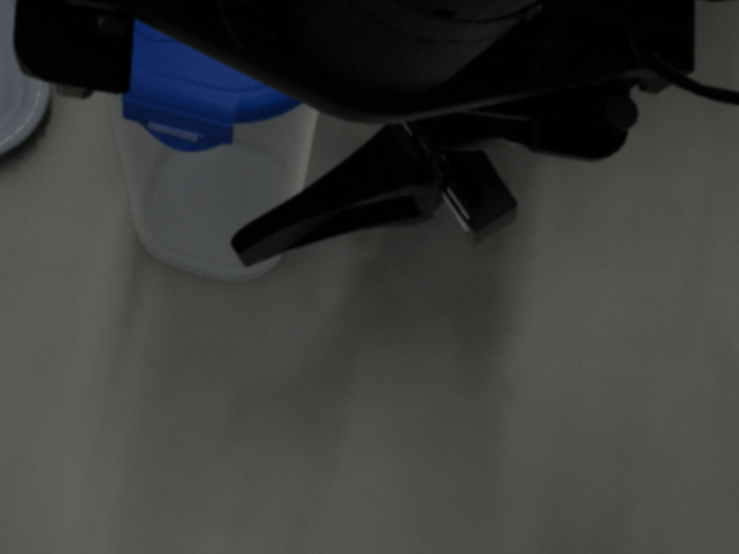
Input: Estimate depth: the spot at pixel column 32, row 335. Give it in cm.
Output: 66
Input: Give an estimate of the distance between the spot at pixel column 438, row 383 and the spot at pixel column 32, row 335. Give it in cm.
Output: 16
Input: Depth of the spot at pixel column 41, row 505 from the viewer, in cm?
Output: 64
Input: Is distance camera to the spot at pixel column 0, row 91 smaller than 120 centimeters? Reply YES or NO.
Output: YES
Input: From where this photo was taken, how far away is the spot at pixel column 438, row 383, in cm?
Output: 66
